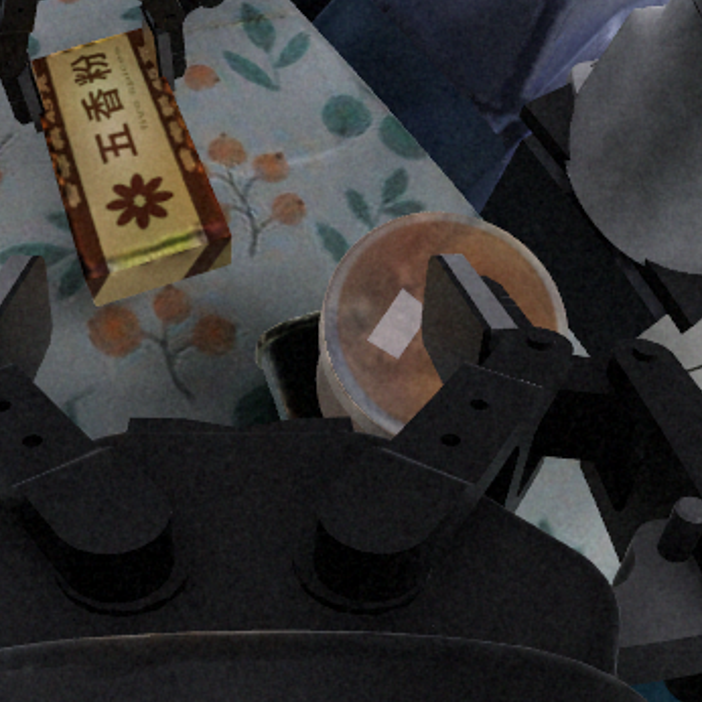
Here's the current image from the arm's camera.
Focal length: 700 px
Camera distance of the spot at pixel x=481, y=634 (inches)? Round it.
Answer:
3 in
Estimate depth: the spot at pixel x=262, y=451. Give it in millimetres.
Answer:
90 mm
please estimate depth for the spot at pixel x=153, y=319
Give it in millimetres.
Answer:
341 mm
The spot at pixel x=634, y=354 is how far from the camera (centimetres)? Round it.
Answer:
11 cm
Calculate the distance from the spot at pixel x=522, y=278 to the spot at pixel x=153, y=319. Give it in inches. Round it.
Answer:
8 in
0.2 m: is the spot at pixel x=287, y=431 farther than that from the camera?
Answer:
No
